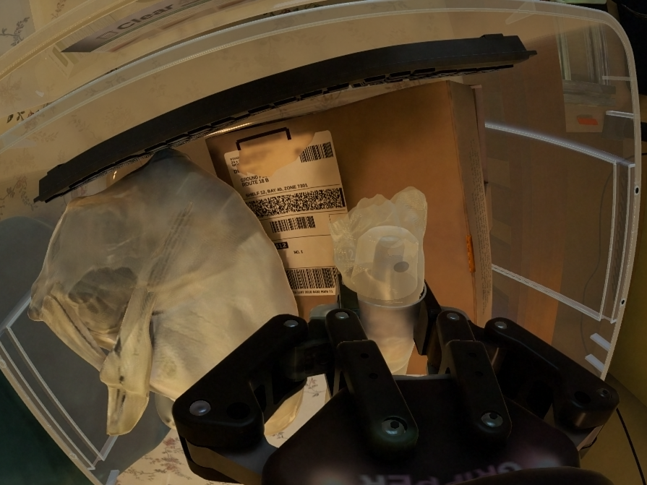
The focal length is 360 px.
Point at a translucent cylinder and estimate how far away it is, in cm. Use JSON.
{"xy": [388, 235], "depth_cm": 13.9}
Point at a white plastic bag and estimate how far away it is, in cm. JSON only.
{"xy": [174, 232], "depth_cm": 24.7}
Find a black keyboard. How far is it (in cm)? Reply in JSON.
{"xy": [149, 140], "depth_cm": 23.8}
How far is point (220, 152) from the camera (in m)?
0.310
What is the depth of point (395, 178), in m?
0.282
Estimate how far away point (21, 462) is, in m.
0.221
